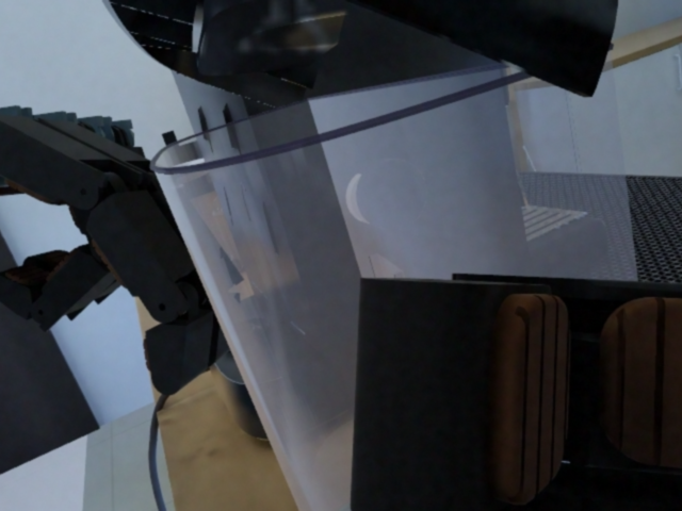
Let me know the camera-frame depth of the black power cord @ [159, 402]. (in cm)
47.6 cm
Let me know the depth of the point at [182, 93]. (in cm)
46.8 cm
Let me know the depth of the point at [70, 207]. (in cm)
24.7 cm
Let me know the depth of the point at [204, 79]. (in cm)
23.6 cm
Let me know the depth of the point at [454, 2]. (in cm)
6.2 cm
